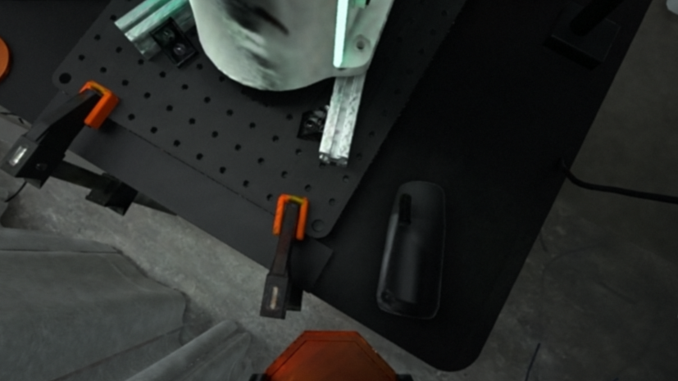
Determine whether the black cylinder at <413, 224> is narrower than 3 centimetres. No
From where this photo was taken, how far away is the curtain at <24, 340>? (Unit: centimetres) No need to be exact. Approximately 49 centimetres.
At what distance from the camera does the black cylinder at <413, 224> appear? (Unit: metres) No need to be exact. I'd estimate 0.24 metres.
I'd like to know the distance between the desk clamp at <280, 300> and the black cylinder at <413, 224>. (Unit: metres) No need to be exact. It's about 0.12 metres.
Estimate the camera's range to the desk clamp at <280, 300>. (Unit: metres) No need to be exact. Depth: 0.22 metres.
